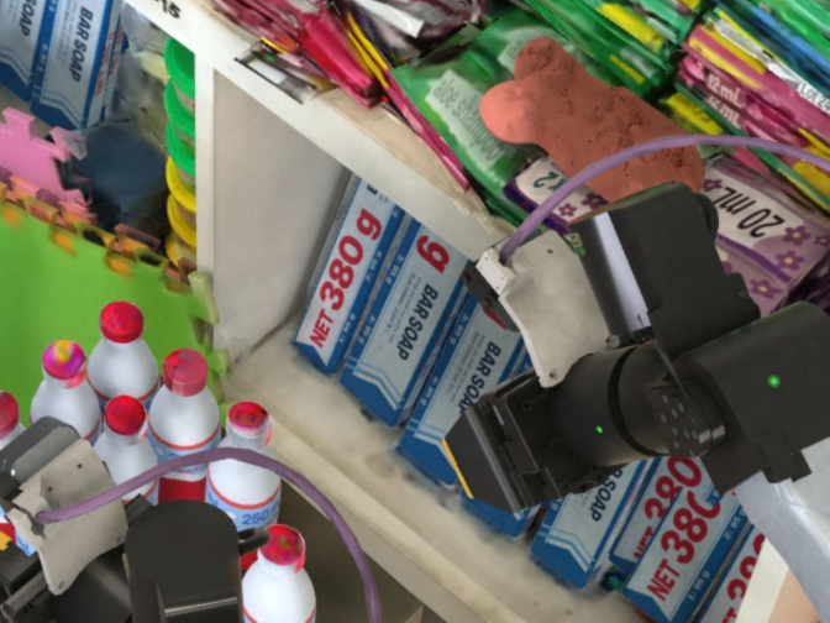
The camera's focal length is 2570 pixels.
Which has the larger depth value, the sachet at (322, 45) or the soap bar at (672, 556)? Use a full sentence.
Depth comparison of the sachet at (322, 45) and the soap bar at (672, 556): the farther is the soap bar.

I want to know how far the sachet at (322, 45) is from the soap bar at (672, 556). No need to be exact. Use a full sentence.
Between the sachet at (322, 45) and the soap bar at (672, 556), the distance is 0.6 m.

